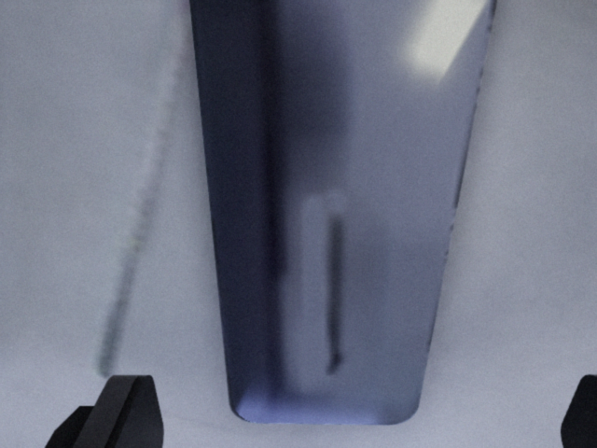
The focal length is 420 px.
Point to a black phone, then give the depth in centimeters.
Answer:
(316,203), 12.6 centimeters

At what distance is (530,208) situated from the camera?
14.5cm

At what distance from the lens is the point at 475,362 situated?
17.8 cm

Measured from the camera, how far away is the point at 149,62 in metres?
0.124

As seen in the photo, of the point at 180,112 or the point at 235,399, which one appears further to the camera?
the point at 235,399

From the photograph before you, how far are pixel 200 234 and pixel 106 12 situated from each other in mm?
74

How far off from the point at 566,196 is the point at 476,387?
9.3 centimetres

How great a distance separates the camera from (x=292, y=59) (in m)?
0.108

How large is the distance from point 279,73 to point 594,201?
4.61 inches

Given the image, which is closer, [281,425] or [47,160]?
[47,160]

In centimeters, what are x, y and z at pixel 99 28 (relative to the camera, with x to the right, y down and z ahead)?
(-5.7, -5.6, 12.0)

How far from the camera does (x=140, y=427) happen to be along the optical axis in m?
0.076

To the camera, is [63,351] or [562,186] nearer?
[562,186]

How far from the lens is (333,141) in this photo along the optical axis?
4.63 inches

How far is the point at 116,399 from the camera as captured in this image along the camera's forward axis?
7.3 centimetres

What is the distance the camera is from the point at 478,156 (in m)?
0.136

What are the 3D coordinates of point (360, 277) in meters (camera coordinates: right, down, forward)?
(0.021, 0.018, 0.138)

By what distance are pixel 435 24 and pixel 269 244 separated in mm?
77
